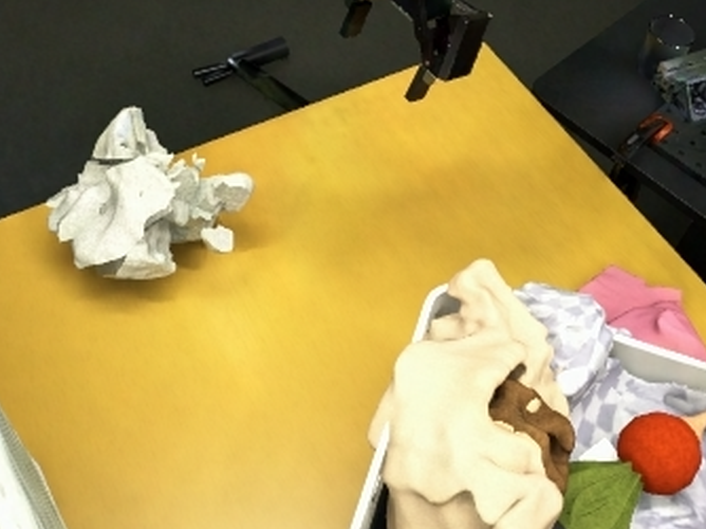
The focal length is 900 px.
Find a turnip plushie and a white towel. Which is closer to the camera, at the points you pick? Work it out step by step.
Turnip plushie: pixel (637, 462), depth ≈ 72.8 cm
White towel: pixel (129, 225), depth ≈ 88.2 cm
Depths: 72.8 < 88.2
Closer to the camera: turnip plushie
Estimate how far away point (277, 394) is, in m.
0.901
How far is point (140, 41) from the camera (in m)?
2.243
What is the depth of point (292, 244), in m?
1.015
